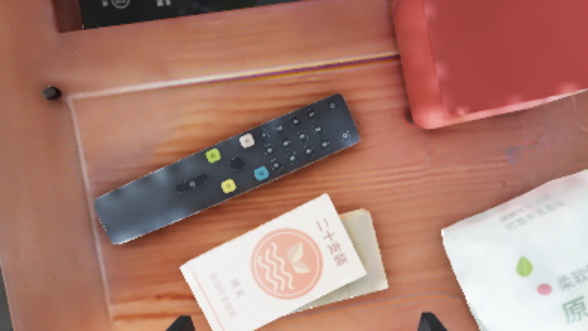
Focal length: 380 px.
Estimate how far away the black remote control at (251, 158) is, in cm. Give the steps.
Actual span ≈ 17.7 cm
Edge pixels: (101, 223), (351, 116)
Apparent span = sqrt((351 - 101)^2 + (223 - 116)^2) = 272 px
Depth = focal length * actual span / apparent span = 380 * 17.7 / 272 = 24.7 cm
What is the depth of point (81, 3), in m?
0.283
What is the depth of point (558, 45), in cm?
20.5
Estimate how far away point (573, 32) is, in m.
0.205
